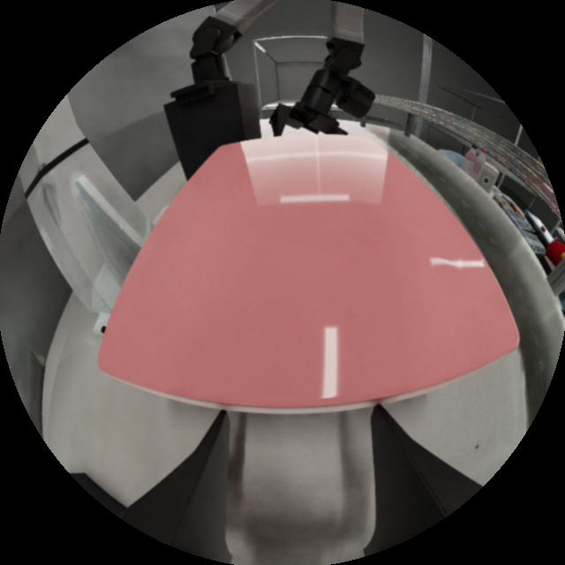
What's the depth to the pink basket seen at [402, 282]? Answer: About 7.3cm
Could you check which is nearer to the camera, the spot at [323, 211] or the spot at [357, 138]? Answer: The spot at [323, 211]
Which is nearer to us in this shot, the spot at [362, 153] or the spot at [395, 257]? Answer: The spot at [395, 257]
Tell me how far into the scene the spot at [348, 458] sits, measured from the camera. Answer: About 10.8cm
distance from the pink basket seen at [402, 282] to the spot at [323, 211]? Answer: About 5.9cm
